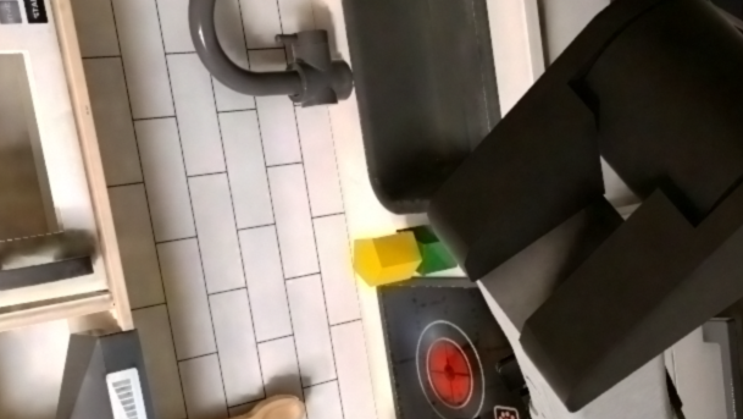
Could you tell me whether the yellow block at (x=375, y=263) would fit into a gap 130 millimeters wide? Yes.
Estimate how far from the lens the tap spout at (x=210, y=43) is. (Unit: millimetres) Maybe 885 millimeters.
